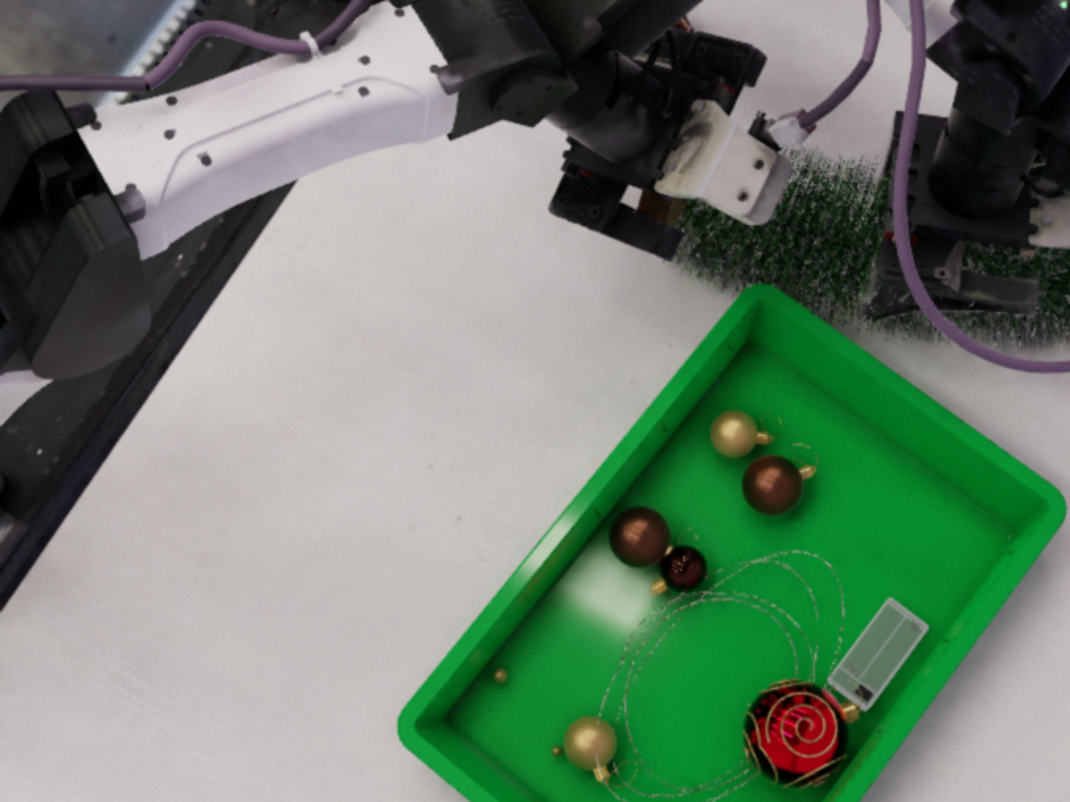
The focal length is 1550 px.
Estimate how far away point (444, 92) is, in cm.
78.2
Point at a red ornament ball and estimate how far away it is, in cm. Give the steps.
Pixel: (790, 715)
Edge pixels: (743, 716), (848, 751)
Size in the image = √((848 - 743)² + (751 - 716)²) = 111 px
True size ≈ 6.5 cm
Depth = focal length · true size / size in the image = 1550 · 6.5 / 111 = 90.8 cm
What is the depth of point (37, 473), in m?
1.053
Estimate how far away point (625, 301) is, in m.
1.076
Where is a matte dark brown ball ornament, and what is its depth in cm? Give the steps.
Pixel: (649, 539)
Edge pixels: (618, 515), (662, 559)
Size in the image = √((662 - 618)² + (559 - 515)²) = 62 px
True size ≈ 4.0 cm
Depth = focal length · true size / size in the image = 1550 · 4.0 / 62 = 100.0 cm
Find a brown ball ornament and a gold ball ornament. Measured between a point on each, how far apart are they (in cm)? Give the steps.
Brown ball ornament: at (763, 485), depth ≈ 98.6 cm
Gold ball ornament: at (736, 435), depth ≈ 100.4 cm
Gap across the image ≈ 3.5 cm
Depth gap = 100.4 - 98.6 = 1.8 cm
Total distance = √(gap across the image² + depth gap²) = √(3.5² + 1.8²) = 3.9 cm
